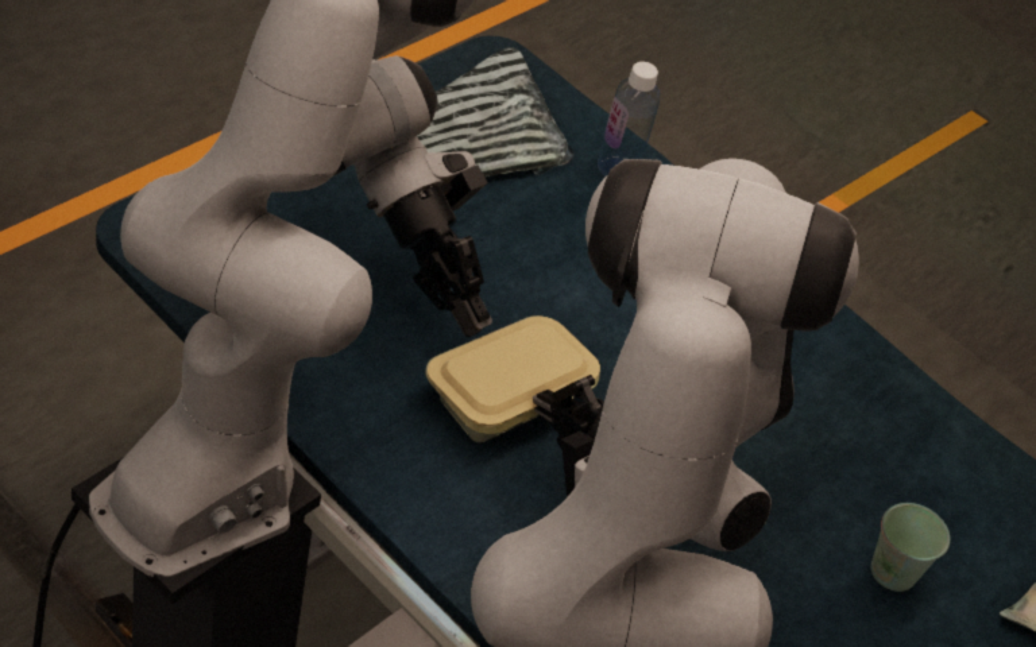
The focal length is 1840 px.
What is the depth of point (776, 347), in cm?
177.2
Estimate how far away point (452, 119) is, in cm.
244.7
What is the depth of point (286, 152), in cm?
165.6
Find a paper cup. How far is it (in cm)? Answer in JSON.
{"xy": [908, 531], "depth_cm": 207.3}
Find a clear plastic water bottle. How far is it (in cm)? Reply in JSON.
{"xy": [633, 128], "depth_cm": 236.8}
